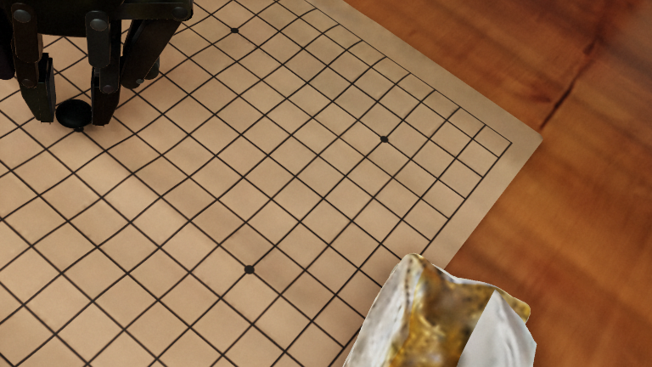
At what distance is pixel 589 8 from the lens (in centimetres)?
64.1

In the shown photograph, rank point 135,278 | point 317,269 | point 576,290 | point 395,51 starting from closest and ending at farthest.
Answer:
point 135,278, point 317,269, point 576,290, point 395,51

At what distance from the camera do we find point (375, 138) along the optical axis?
1.522 ft

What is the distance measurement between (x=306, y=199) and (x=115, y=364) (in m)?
0.148

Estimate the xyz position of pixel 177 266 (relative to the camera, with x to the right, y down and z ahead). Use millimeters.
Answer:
(-82, 45, 375)

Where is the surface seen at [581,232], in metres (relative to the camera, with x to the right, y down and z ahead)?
(0.173, 0.033, 0.461)

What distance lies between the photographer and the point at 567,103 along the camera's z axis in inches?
21.65

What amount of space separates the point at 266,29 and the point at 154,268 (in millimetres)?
211

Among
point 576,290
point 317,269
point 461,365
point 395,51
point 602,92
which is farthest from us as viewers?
point 602,92

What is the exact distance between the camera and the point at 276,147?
438 mm

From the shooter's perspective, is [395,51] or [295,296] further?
[395,51]

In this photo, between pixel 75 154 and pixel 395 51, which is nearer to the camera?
pixel 75 154

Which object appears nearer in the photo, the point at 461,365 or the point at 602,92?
the point at 461,365

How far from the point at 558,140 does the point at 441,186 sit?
12.5 cm

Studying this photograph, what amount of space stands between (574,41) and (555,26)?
0.021 m

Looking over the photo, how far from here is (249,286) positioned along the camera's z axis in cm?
37.6

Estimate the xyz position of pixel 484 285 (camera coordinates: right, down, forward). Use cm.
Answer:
(8.7, 5.6, 37.5)

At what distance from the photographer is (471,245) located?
0.432 meters

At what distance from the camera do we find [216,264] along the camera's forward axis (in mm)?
379

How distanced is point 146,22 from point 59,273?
0.448 ft

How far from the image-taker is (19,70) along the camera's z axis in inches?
13.62

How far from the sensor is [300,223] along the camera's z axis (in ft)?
1.347

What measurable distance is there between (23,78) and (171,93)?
10.9 centimetres
